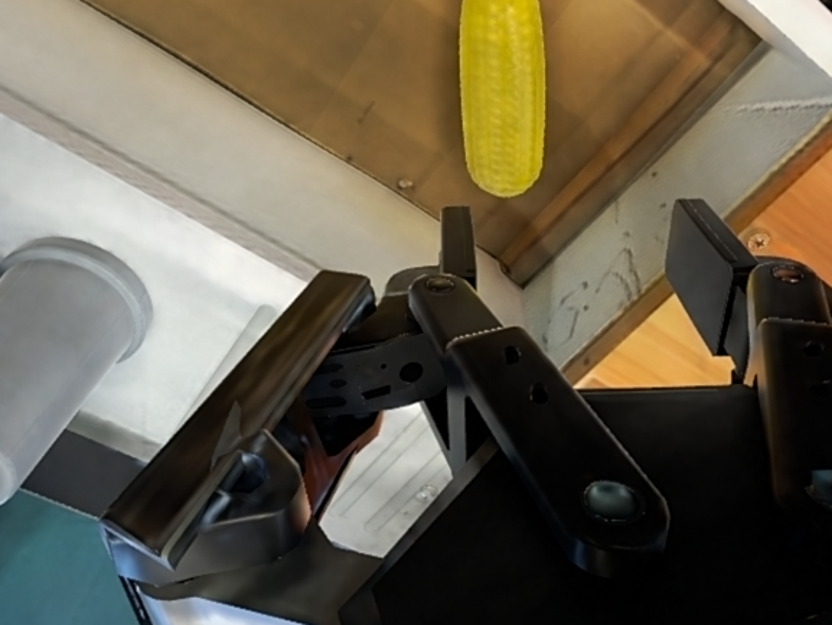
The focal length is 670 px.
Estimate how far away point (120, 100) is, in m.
0.237
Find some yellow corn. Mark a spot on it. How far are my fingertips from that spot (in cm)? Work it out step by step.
Where the fingertips would meet: at (566, 232), depth ≈ 17.0 cm
Yellow corn: at (508, 51), depth ≈ 24.7 cm
Ahead = object depth - fingertip depth = 24.7 - 17.0 = 7.7 cm
Right of the fingertips ≈ -0.8 cm
Down from the fingertips ≈ -7.2 cm
Distance = √(ahead² + right² + down²) = √(7.7² + (-0.8)² + (-7.2)²) = 10.6 cm
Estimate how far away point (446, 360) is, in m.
0.104
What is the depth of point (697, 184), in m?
0.251
